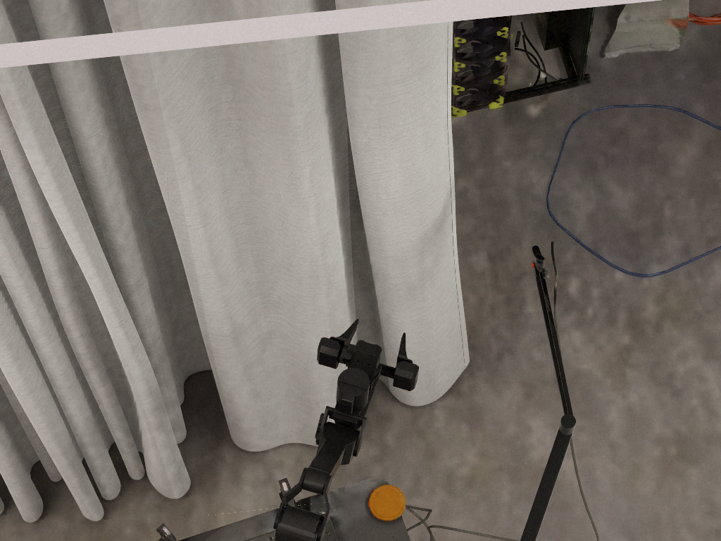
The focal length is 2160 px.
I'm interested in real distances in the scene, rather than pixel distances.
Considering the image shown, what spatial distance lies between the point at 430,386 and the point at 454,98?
0.74 m

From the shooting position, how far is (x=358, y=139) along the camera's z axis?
354.1 cm

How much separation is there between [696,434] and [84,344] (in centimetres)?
153.9

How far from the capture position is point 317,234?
12.537 ft

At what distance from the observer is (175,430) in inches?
190.97

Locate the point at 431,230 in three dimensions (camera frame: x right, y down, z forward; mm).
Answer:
(132, -73, 3988)

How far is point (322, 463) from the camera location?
3.71 metres

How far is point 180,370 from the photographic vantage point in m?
4.90

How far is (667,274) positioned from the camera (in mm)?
5086

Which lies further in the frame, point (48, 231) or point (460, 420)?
point (460, 420)

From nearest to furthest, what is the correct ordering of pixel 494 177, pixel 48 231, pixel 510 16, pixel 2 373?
pixel 48 231
pixel 2 373
pixel 510 16
pixel 494 177

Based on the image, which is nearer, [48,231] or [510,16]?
[48,231]

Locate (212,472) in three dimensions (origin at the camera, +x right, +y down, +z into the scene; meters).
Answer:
(-0.339, 0.461, 4.935)

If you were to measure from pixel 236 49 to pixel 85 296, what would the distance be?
3.239 ft

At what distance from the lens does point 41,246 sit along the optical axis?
146.61 inches

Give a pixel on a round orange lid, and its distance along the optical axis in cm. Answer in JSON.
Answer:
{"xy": [387, 501], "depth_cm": 401.5}

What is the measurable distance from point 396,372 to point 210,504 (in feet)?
3.73

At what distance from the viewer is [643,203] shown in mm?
5153
